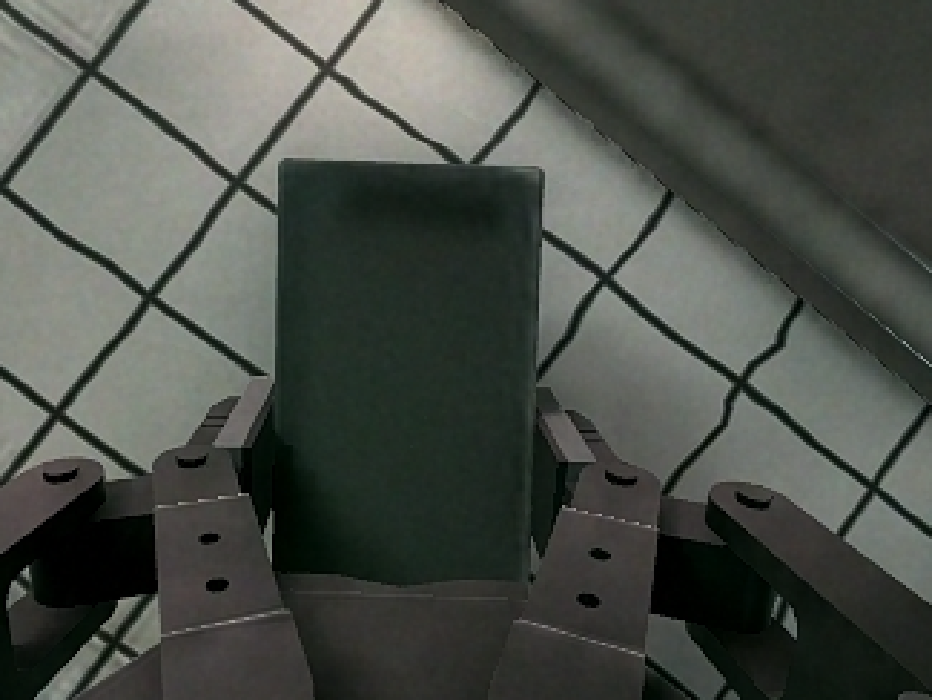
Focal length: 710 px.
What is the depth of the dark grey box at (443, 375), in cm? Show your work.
True span ≈ 4.9 cm
Edge pixels: (275, 370), (535, 379)
Span in the image = √((535 − 275)² + (379 − 370)²) = 260 px
Distance from the camera = focal length × true span ÷ span in the image = 710 × 4.9 ÷ 260 = 13.4 cm
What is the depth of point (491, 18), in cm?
18.9
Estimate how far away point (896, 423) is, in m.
0.20
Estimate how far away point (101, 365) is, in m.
0.18
